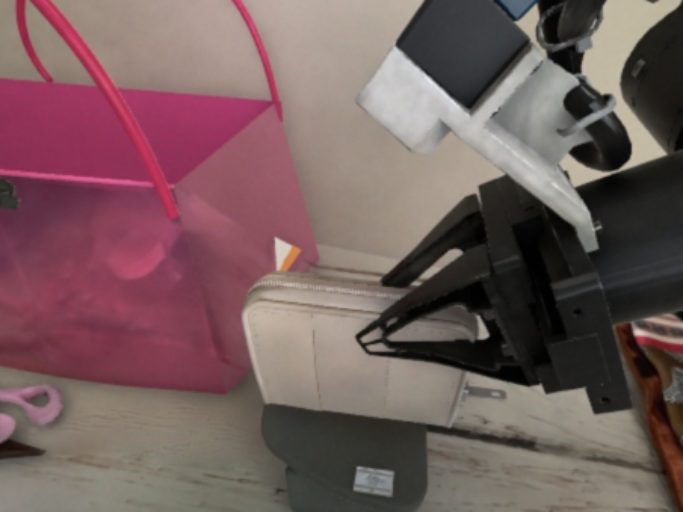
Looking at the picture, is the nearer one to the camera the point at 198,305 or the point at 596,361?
the point at 596,361

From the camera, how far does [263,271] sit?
378 mm

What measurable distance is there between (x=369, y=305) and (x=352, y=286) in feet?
0.049

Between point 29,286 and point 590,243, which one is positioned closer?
point 590,243

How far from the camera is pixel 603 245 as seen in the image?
12.2 cm

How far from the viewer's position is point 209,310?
11.76 inches

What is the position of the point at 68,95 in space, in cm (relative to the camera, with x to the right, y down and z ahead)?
(-28.9, -17.2, 45.8)

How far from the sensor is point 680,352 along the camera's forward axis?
35.7cm

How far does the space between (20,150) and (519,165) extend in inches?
23.17

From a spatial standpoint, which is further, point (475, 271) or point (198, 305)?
point (198, 305)

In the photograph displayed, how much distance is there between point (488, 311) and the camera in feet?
0.441

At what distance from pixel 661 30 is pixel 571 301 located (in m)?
0.153

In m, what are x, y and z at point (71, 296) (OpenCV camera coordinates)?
(-0.190, 0.030, 0.303)

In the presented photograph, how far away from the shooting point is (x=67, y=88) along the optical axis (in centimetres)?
45.3

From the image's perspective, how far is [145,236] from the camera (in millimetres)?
262

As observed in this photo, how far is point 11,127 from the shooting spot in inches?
19.35

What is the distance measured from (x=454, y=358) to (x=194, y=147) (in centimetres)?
40.5
